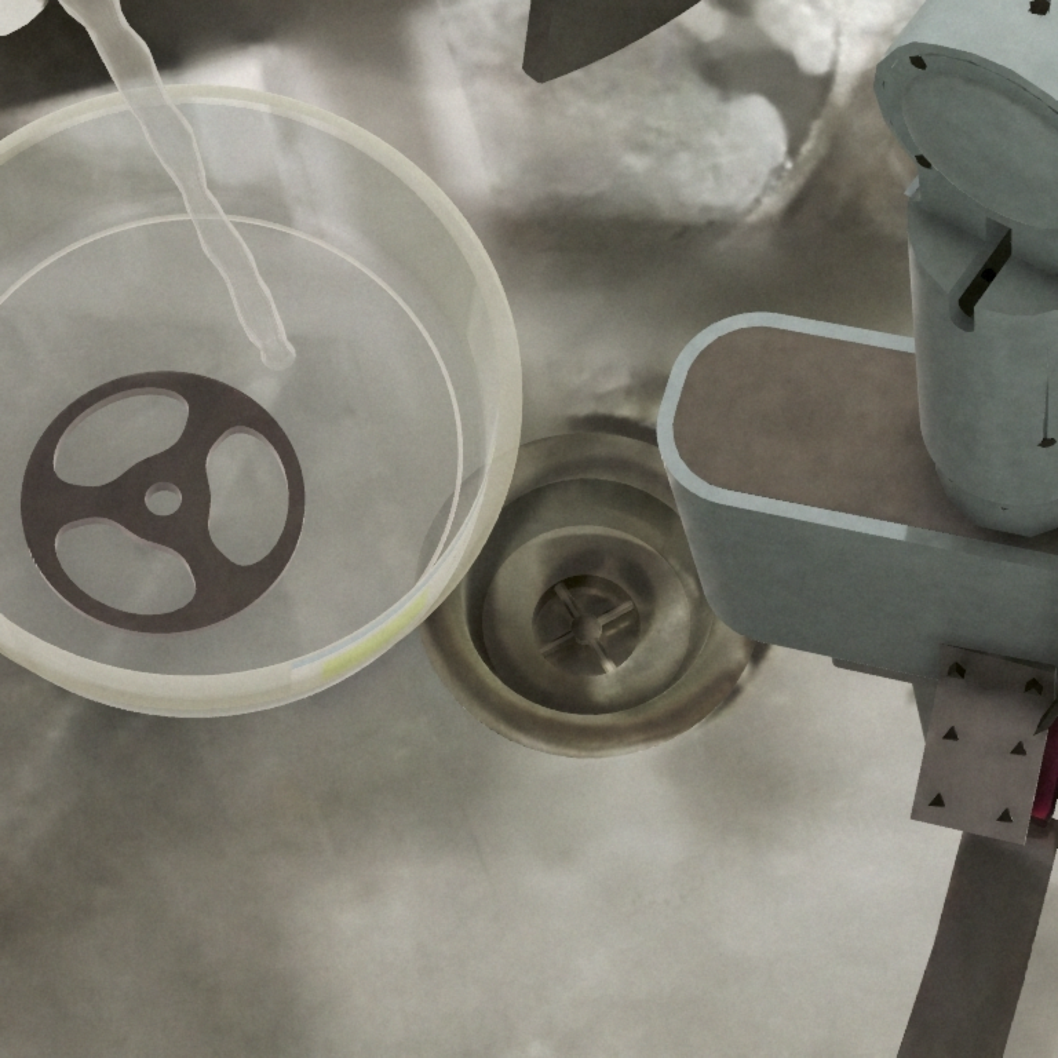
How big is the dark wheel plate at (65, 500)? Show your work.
Real size: about 9.8 cm
Edge pixels: (21, 504), (304, 504)
Apparent size = 304 - 21 = 283 px
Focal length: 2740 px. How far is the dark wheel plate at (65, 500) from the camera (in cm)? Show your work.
Distance from the camera = focal length * real size / apparent size = 2740 * 9.8 / 283 = 94.9 cm
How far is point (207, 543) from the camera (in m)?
0.95
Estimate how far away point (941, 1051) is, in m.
0.72
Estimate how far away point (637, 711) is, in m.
0.95
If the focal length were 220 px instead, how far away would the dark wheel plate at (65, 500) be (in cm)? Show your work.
Distance from the camera = focal length * real size / apparent size = 220 * 9.8 / 283 = 7.6 cm
